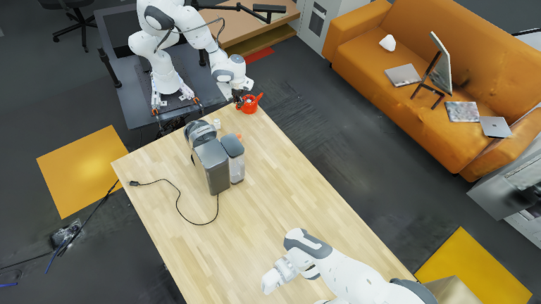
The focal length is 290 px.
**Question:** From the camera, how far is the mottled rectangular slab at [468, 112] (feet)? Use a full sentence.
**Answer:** Seen from the camera, the mottled rectangular slab at [468, 112] lies at a depth of 7.8 ft.

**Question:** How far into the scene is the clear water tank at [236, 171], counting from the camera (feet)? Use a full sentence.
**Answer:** In this image, the depth of the clear water tank at [236, 171] is roughly 4.7 ft.

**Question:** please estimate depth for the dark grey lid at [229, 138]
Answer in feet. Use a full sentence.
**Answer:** The dark grey lid at [229, 138] lies at roughly 4.4 ft from the camera.

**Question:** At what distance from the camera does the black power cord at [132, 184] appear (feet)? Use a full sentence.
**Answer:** The camera sees the black power cord at [132, 184] at a depth of 4.9 ft.

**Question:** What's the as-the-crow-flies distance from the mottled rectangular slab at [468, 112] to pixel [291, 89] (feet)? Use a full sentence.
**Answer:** The direct distance between the mottled rectangular slab at [468, 112] and pixel [291, 89] works out to 5.1 ft.

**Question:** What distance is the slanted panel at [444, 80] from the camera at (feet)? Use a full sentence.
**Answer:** In camera coordinates, the slanted panel at [444, 80] has a depth of 7.4 ft.

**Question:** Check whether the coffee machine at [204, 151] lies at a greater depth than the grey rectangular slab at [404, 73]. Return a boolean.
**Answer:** False

